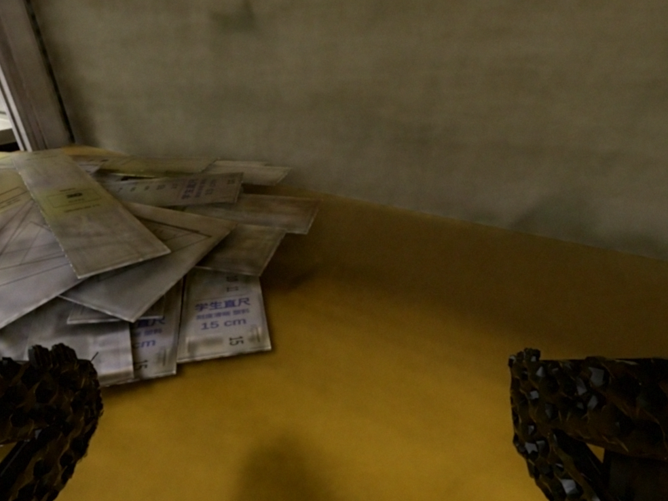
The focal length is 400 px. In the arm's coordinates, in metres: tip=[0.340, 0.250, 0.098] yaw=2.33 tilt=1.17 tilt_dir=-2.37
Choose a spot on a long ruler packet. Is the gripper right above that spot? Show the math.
Long ruler packet: pixel (68, 201)
Where the gripper would land: (305, 498)
Gap right in the image ≈ -0.133 m
Gap up in the image ≈ 0.152 m
Image right, in the arm's axes = (cos(yaw), sin(yaw)) = (cos(2.33), sin(2.33)) = (-0.688, 0.725)
Image up, in the arm's axes = (-sin(yaw), cos(yaw)) = (-0.725, -0.688)
Move = gap right × image right + gap up × image up = -0.133 × (-0.688, 0.725) + 0.152 × (-0.725, -0.688) = (-0.019, -0.201) m
Target = tip + move = (0.340, 0.250) + (-0.019, -0.201) = (0.321, 0.049) m
Distance to move = √((-0.019)² + (-0.201)²) = 0.202 m
Lined up (within 0.02 m)? 0.202 ≥ 0.02, so no
